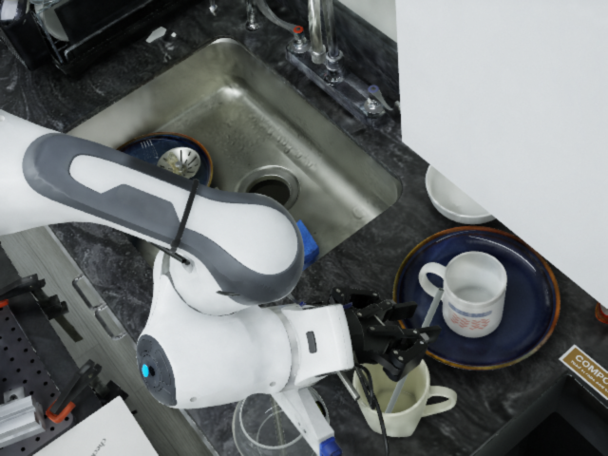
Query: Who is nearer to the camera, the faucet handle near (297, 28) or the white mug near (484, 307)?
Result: The white mug.
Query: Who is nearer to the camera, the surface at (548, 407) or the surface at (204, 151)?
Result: The surface at (548, 407).
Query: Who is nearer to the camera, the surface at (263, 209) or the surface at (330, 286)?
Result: The surface at (263, 209).
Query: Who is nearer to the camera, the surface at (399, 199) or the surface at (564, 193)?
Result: The surface at (564, 193).
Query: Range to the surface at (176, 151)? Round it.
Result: 1.52m.
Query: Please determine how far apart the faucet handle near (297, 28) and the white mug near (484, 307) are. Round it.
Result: 0.64m.
